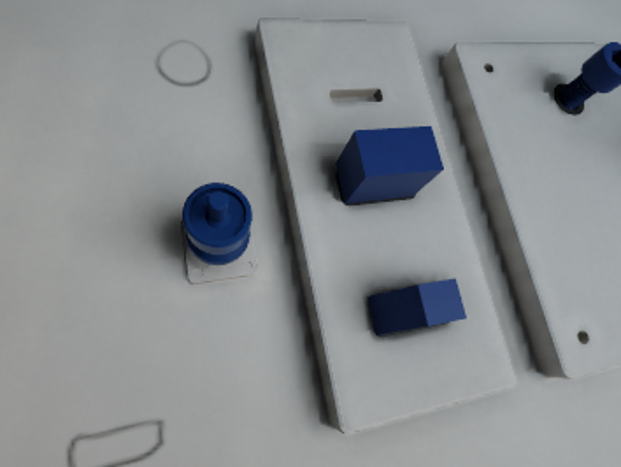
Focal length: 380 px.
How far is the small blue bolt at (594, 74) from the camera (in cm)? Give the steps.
Actual size ≈ 1.2 cm
Opposite edges: (585, 61), (606, 92)
Size in the image = sqrt((606 - 585)^2 + (92 - 61)^2) = 37 px
Distance = focal length * actual size / size in the image = 380 * 1.2 / 37 = 12.3 cm
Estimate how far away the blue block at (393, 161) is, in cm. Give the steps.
Actual size ≈ 2.6 cm
Opposite edges: (336, 168), (440, 157)
Size in the image = sqrt((440 - 336)^2 + (168 - 157)^2) = 105 px
Distance = focal length * actual size / size in the image = 380 * 2.6 / 105 = 9.4 cm
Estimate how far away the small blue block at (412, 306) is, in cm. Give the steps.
Actual size ≈ 2.2 cm
Opposite edges: (370, 315), (461, 297)
Size in the image = sqrt((461 - 370)^2 + (315 - 297)^2) = 93 px
Distance = focal length * actual size / size in the image = 380 * 2.2 / 93 = 9.0 cm
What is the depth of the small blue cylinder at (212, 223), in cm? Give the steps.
Actual size ≈ 1.3 cm
Opposite edges: (184, 223), (250, 223)
Size in the image = 250 - 184 = 66 px
Distance = focal length * actual size / size in the image = 380 * 1.3 / 66 = 7.5 cm
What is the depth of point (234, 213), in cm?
7.8
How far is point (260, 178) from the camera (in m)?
0.108
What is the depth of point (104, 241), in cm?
9.4
